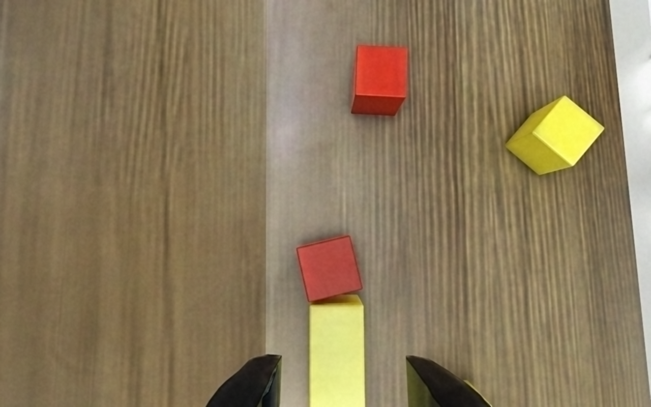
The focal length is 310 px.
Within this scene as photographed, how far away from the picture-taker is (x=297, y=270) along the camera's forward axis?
0.191 metres

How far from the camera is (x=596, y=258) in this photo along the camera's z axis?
19.2 cm

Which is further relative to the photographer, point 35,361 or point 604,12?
point 604,12

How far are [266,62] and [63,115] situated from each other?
0.133m

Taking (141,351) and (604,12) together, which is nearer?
(141,351)

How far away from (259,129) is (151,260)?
104mm

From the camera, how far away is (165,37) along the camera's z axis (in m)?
0.204

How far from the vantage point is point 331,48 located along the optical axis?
0.669 ft

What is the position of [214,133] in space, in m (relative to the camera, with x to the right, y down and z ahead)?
(-0.070, -0.044, 0.198)

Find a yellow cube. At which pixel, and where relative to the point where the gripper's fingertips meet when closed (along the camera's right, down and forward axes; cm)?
(564, 131), offset (12.3, -11.7, 3.6)

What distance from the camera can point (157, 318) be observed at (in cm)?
18.8

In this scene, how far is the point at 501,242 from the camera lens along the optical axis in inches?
7.59

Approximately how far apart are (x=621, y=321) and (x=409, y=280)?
0.426 ft

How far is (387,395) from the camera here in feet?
0.605

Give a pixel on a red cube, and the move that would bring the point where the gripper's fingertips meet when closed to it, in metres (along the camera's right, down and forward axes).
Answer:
(342, 276), offset (0.001, -0.039, 0.028)

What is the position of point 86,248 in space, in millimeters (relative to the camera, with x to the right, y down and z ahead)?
(-146, 28, 191)

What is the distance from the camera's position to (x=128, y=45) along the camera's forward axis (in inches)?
8.01

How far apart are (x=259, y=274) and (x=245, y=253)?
0.050 feet
